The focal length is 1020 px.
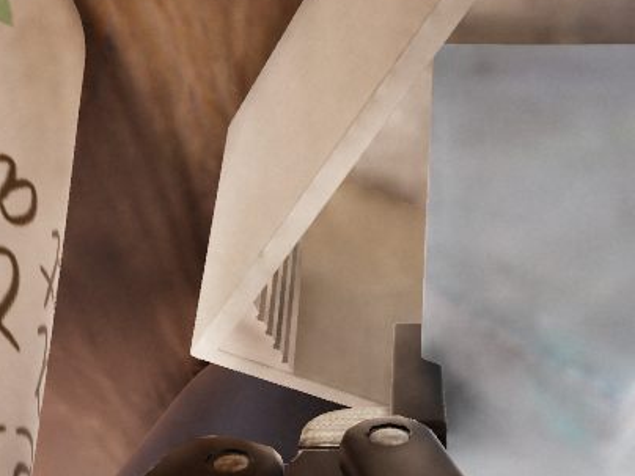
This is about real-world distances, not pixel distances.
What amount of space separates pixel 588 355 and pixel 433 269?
24mm

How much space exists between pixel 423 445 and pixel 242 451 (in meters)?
0.021

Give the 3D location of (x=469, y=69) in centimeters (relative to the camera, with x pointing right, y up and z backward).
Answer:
(2.5, 2.8, -16.7)

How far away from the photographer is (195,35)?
8.09 inches

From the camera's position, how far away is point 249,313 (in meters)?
0.170

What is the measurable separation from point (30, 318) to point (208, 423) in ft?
0.287

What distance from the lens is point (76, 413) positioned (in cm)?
30.3

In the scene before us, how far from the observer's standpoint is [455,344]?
139 millimetres

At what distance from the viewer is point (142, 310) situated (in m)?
0.267

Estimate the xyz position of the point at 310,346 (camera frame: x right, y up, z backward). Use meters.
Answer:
(-0.001, -0.020, -0.188)

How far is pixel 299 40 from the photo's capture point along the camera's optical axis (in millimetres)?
188

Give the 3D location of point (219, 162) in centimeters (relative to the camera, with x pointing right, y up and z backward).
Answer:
(-2.2, 1.7, -22.9)

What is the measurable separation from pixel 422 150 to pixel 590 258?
84mm

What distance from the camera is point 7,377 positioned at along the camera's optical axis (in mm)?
136

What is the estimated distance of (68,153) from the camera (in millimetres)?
181

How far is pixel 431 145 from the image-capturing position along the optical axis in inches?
6.11
